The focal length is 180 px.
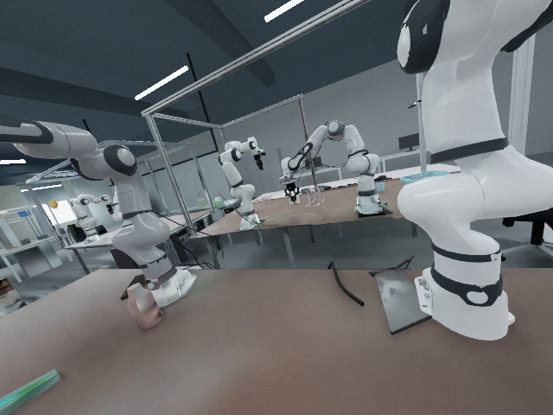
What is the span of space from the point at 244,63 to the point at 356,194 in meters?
1.50

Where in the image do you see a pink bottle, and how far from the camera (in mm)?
(147, 319), 693 mm

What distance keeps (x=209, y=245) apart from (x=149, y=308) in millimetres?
1283

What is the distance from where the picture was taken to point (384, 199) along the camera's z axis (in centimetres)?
150.6

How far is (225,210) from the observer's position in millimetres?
3130

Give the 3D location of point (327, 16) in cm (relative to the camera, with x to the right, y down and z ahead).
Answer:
(27.6, -104.0, 95.7)

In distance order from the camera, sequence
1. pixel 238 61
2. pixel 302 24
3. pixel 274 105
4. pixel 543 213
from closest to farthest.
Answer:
pixel 302 24
pixel 238 61
pixel 543 213
pixel 274 105

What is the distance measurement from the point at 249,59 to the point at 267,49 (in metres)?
0.13

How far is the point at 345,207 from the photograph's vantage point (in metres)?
1.56

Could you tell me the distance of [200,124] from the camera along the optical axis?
7.108 ft

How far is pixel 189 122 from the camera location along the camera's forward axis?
6.619 ft

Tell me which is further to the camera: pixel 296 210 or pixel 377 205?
pixel 296 210

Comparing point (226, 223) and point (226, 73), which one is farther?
point (226, 223)

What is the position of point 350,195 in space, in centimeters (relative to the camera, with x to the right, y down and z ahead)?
(78.9, -12.5, 187.2)

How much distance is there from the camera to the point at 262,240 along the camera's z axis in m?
3.08

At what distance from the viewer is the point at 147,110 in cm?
153.5

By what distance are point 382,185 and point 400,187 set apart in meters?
0.20

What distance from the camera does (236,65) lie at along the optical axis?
3.885 feet
